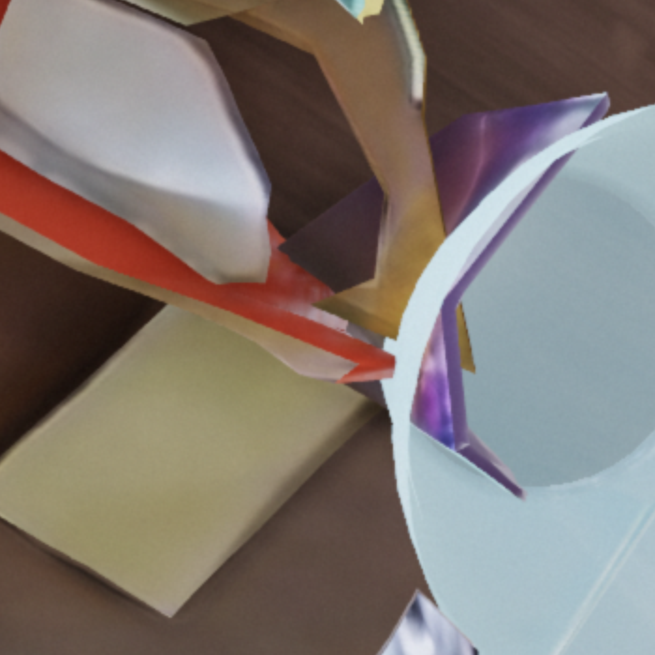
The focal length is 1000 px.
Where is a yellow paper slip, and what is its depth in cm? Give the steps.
Position in the image: (212, 425)
Edge pixels: (95, 370), (254, 531)
Apparent span = √((254 - 95)² + (531 - 370)²) = 226 px
Real span ≈ 6.5 cm
Depth = focal length × real span / apparent span = 1000 × 6.5 / 226 = 28.8 cm
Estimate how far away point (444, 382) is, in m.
0.21
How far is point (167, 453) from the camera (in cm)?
28.7
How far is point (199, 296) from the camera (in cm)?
20.2
